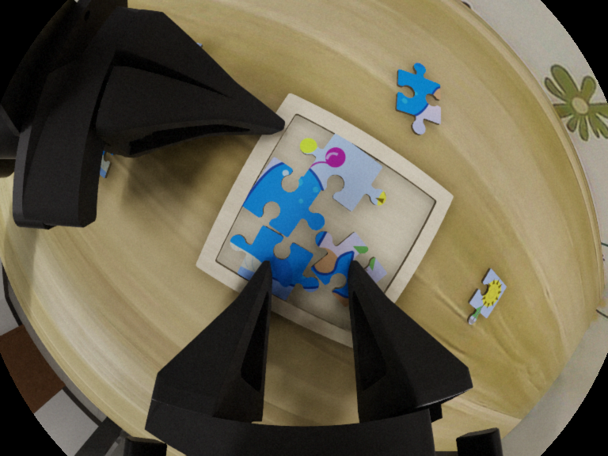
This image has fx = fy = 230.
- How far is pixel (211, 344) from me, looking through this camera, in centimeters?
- Roughly 5.5 cm
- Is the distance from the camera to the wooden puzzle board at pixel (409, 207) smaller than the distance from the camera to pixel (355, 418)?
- Yes
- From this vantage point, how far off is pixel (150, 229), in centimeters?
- Roughly 12.0 cm
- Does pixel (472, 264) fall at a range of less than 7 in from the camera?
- Yes
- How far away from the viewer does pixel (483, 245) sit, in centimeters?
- Roughly 12.0 cm
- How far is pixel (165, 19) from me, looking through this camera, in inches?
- Roughly 1.5 in
